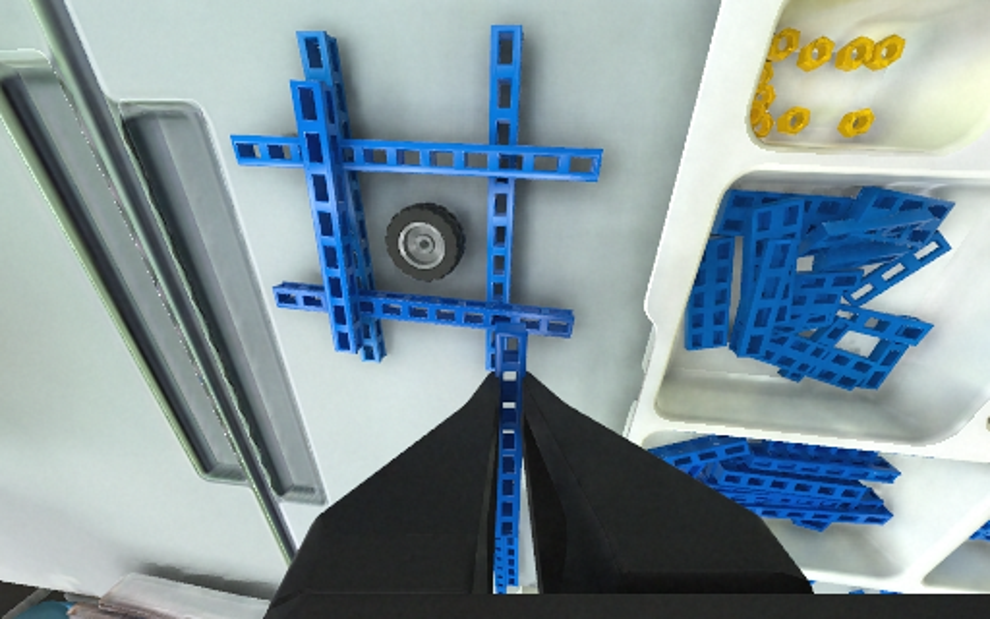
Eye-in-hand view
(1) What is the lateral distance, with direction, from the gripper tips to the blue construction toy @ x=793, y=351?
Solution: 4.7 inches to the right
(2) Is the yellow hexagonal ring at a distance of less than 12 inches from the tips of the gripper fingers? Yes or no?
Solution: Yes
(3) In the wrist view, how should the gripper be shifted to sit in line with the long blue bar @ x=335, y=225?
Solution: 2.4 inches to the left, 2.1 inches up
(4) Still short of the blue construction toy @ x=793, y=351 after the jaws advance 1.4 inches straight ahead? Yes or no?
Solution: No
(5) Tell me the along-axis distance from the gripper's tips to the long blue bar @ x=335, y=225.
Solution: 0.9 inches
